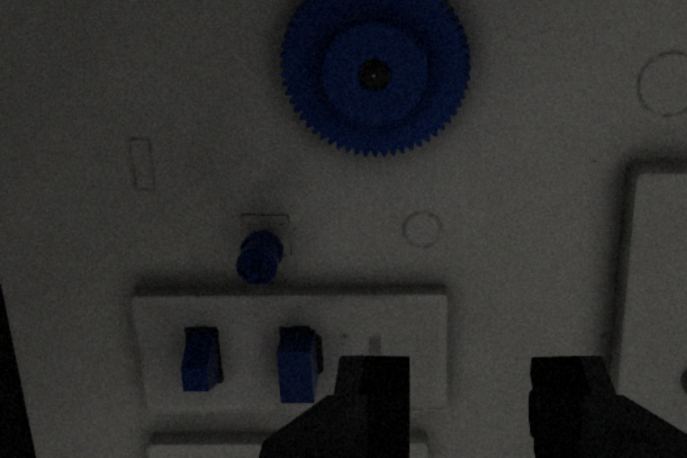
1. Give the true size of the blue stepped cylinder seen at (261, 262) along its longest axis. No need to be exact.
about 2 centimetres
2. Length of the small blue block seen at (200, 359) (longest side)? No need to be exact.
about 2 centimetres
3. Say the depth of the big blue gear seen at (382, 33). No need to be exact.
about 28 centimetres
